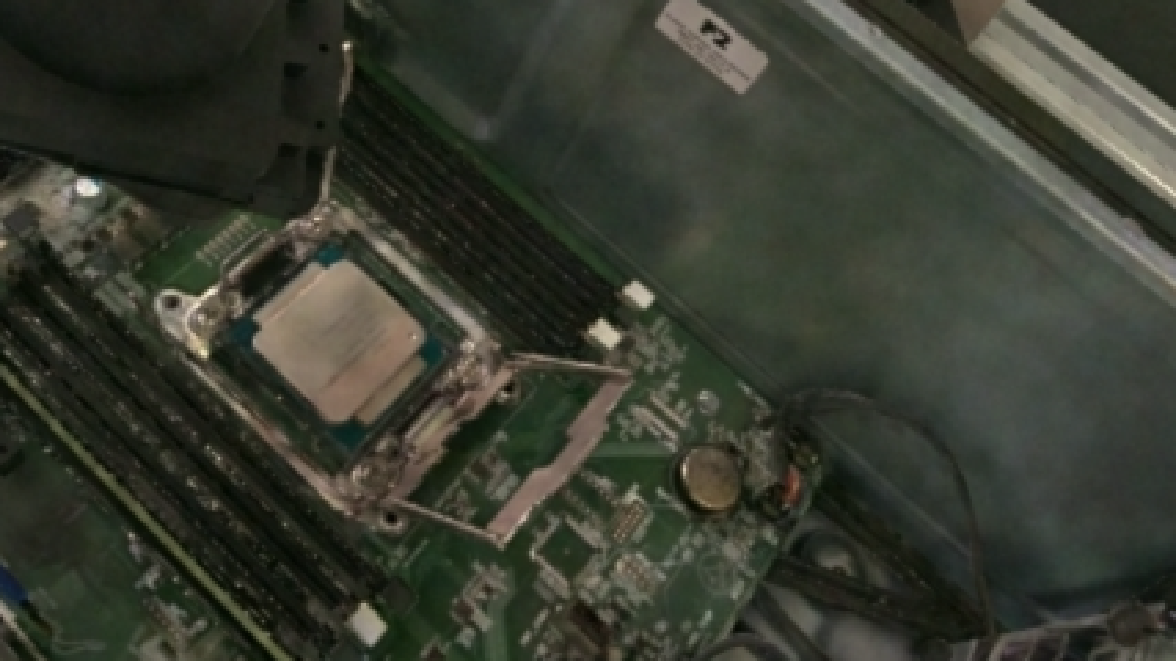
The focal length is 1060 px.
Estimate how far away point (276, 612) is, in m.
0.287
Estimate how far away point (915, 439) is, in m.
0.330
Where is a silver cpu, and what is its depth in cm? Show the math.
Location: (370, 340)
Endpoints: (282, 286), (399, 403)
Span in the image = √((399 − 282)² + (403 − 286)²) = 165 px
Real span ≈ 5.1 cm
Distance from the camera = focal length × real span ÷ span in the image = 1060 × 5.1 ÷ 165 = 32.8 cm
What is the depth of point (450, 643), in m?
0.300
